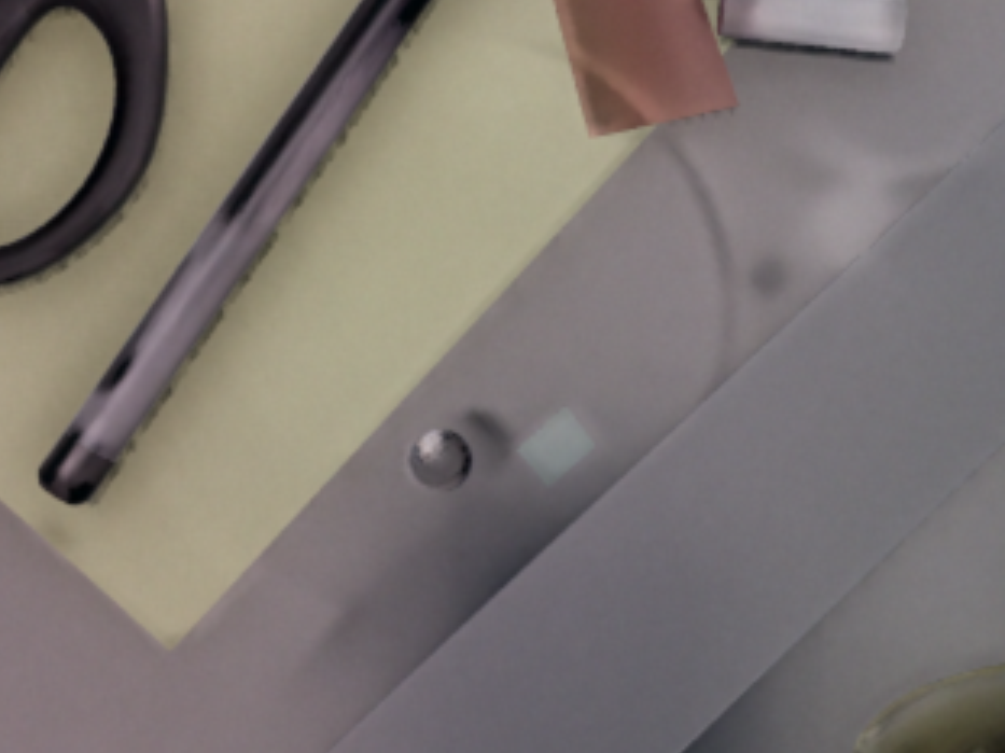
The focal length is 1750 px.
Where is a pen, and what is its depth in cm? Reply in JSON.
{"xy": [273, 169], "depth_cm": 23.3}
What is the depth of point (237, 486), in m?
0.241
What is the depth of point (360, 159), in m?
0.242
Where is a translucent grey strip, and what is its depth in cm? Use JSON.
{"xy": [825, 476], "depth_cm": 24.8}
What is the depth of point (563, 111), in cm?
24.5
